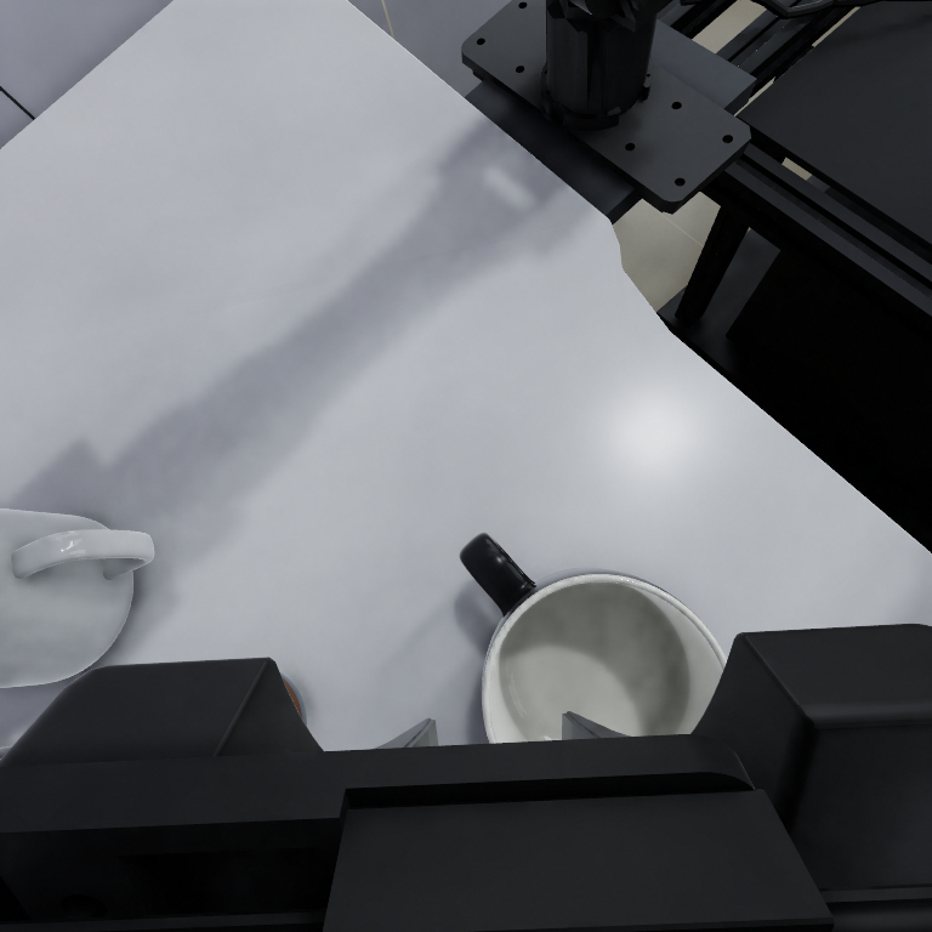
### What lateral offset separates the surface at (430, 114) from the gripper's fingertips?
Left: 1.3 inches.

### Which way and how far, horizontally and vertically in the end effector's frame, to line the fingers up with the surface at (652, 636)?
Right: 3.1 inches, then down: 1.8 inches.

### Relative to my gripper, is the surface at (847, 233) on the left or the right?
Right.

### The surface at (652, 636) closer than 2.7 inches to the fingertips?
No.

